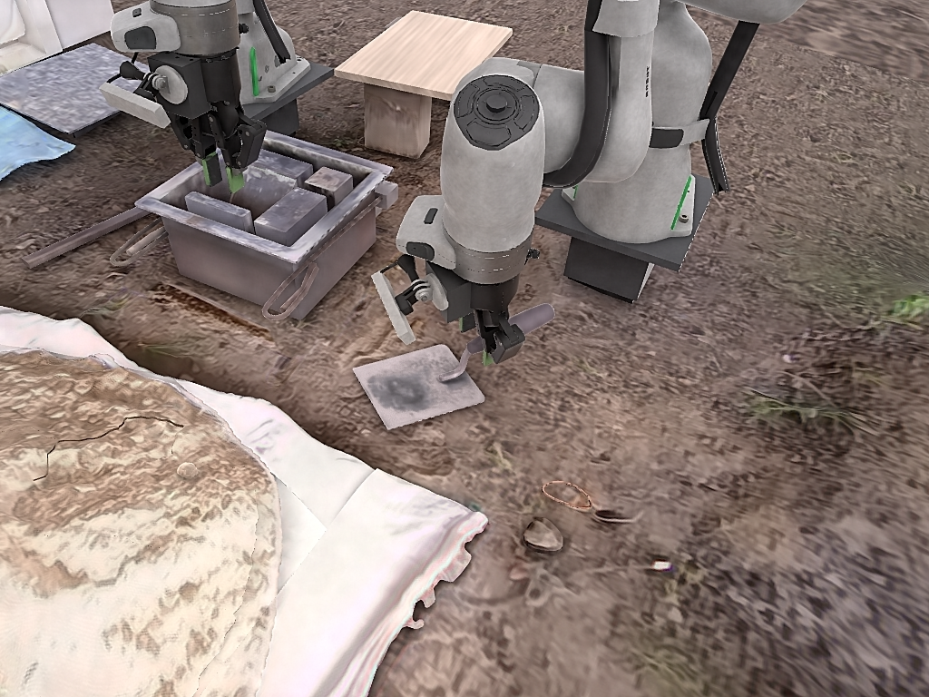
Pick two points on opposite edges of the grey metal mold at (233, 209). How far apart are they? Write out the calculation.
Physical span: about 28.0 cm
Opposite edges: (161, 184), (362, 254)
Apparent span = sqrt((362 - 161)^2 + (254 - 184)^2) = 213 px
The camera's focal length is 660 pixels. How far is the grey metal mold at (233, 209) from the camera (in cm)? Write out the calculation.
Distance from the camera = focal length * physical span / apparent span = 660 * 28.0 / 213 = 86.8 cm
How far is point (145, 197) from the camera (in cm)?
85.8
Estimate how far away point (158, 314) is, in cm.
87.6
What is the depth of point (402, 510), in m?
0.68
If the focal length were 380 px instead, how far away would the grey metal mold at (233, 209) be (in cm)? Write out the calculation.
Distance from the camera = focal length * physical span / apparent span = 380 * 28.0 / 213 = 50.0 cm
